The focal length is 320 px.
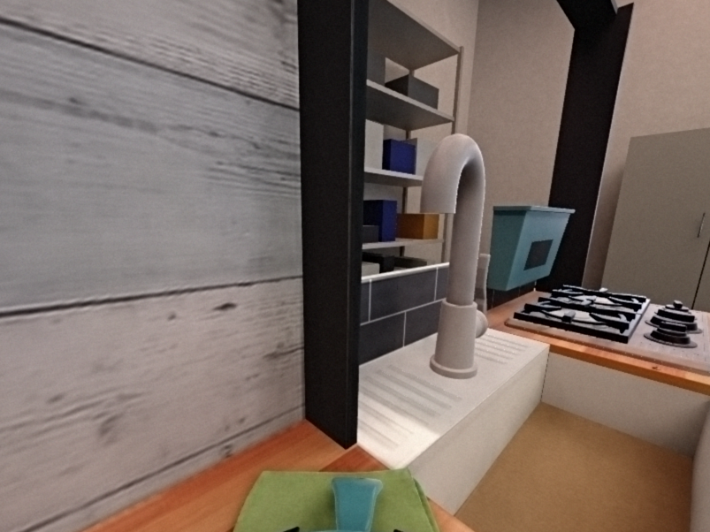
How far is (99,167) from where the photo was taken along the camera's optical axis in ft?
0.494

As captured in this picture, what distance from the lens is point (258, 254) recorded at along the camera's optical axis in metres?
0.212

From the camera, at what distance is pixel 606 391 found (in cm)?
39.3

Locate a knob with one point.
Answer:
(666, 335)

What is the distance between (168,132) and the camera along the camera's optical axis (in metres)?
0.169

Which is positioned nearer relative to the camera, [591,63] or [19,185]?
[19,185]

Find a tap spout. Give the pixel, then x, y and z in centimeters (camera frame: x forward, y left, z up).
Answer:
[453, 181], at (25.1, -7.4, 6.2)

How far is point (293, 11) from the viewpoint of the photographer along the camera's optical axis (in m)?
0.212

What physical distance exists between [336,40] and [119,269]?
0.170 m

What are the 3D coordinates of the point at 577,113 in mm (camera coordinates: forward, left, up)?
(686, -451, 304)

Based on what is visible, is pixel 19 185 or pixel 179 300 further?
pixel 179 300

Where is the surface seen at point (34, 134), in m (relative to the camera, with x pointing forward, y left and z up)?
(0.135, 0.133, 0.053)

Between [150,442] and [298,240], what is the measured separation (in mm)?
153

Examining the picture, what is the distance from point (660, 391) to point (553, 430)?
0.396ft

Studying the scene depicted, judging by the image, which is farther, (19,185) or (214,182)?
(214,182)

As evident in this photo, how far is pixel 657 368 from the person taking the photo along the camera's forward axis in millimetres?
363

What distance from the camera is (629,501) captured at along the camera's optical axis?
0.956ft

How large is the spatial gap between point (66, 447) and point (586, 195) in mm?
848

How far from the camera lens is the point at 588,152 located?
676 millimetres
